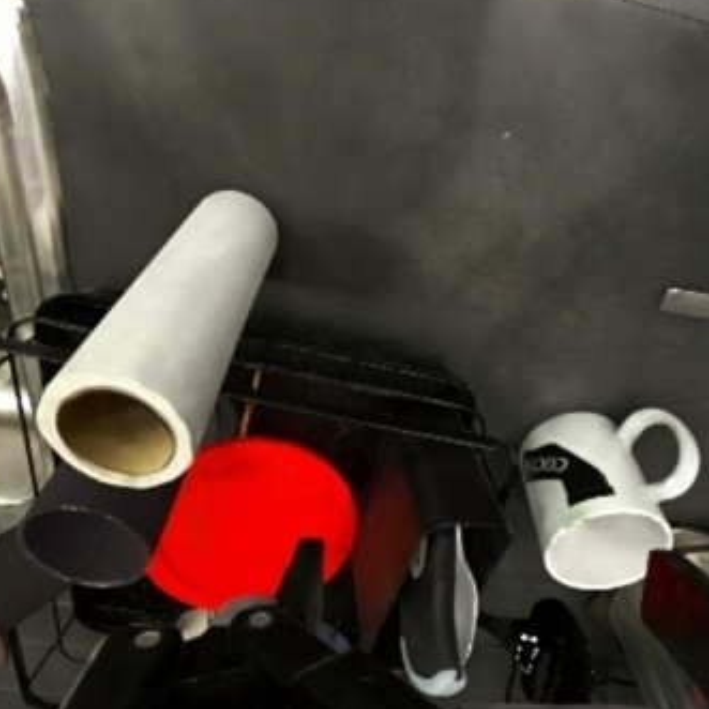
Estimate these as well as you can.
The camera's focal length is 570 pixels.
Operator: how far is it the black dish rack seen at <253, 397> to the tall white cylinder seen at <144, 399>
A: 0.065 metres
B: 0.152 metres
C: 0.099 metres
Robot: C
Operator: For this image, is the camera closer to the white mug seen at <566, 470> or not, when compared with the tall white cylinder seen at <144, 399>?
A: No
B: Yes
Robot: A
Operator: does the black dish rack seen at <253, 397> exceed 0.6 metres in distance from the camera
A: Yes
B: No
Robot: B
